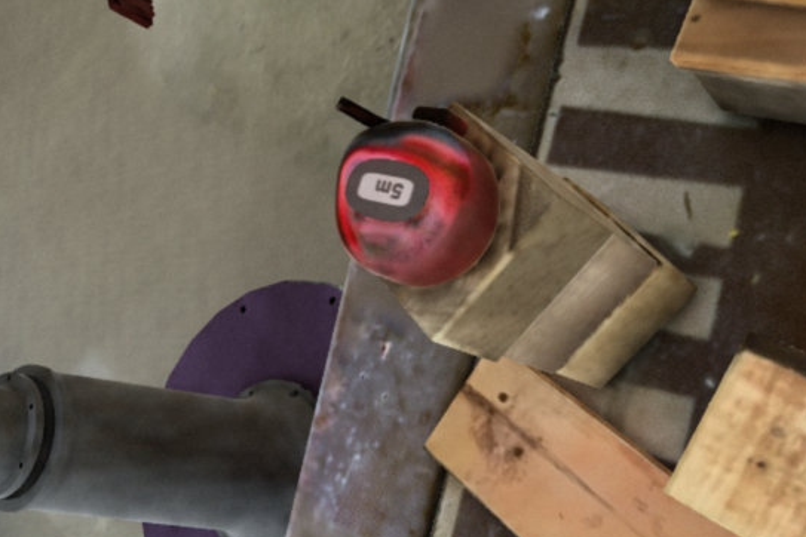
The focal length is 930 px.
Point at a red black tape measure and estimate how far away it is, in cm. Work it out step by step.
Pixel: (423, 190)
Opposite edges: (415, 287), (418, 105)
Span in pixels = √((418 - 415)² + (287 - 105)²) = 182 px
Real span ≈ 8.6 cm
Depth = focal length × real span / span in pixels = 930 × 8.6 / 182 = 43.9 cm
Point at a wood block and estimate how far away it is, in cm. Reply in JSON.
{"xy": [619, 341], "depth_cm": 54.6}
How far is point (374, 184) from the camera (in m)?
0.42
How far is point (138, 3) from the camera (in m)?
0.41
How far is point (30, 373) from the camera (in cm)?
104.6
